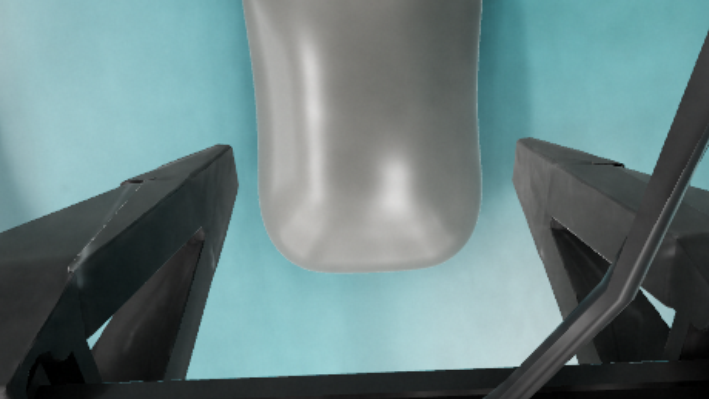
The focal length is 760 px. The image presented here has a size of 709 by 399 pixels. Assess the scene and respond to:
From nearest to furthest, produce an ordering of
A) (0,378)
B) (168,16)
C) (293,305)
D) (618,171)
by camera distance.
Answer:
1. (0,378)
2. (618,171)
3. (168,16)
4. (293,305)

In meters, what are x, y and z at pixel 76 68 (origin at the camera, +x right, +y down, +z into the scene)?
(-0.081, -0.038, 0.223)

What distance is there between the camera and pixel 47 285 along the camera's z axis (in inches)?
3.74

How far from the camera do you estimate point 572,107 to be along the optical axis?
0.739 feet

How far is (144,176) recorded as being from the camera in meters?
0.141

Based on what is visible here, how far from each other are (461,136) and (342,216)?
3.7 centimetres

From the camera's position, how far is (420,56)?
0.188 meters

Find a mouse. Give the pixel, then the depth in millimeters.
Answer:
(342,124), 189 millimeters

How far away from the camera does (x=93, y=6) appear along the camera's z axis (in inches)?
8.58

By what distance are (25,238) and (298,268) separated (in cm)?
13.6

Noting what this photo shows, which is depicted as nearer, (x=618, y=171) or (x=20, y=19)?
(x=618, y=171)

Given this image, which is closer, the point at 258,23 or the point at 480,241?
the point at 258,23

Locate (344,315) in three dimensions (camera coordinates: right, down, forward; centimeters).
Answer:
(-0.3, 3.8, 24.6)

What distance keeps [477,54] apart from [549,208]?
0.065 m

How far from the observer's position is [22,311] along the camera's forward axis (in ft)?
0.300

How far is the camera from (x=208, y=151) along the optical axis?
160 millimetres

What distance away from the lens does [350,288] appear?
0.799ft

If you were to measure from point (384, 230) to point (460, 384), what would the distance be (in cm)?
11.1
